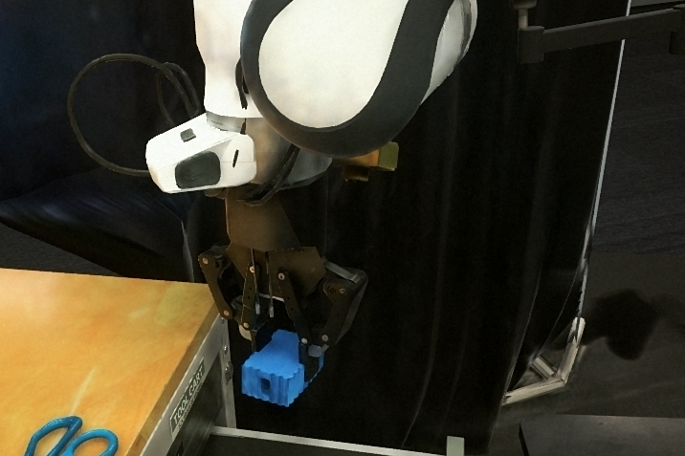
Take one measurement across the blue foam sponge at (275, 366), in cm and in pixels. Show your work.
Actual span ≈ 4.8 cm
Edges: (257, 351), (303, 389)
Apparent span = sqrt((303 - 257)^2 + (389 - 351)^2) = 60 px
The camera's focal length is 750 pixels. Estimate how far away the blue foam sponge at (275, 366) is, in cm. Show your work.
Distance from the camera = focal length * actual span / apparent span = 750 * 4.8 / 60 = 60.0 cm
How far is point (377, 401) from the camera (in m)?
1.66
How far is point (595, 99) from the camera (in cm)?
161.0
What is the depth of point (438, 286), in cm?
159.9
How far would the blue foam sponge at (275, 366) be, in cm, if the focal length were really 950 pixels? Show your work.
Distance from the camera = focal length * actual span / apparent span = 950 * 4.8 / 60 = 76.0 cm
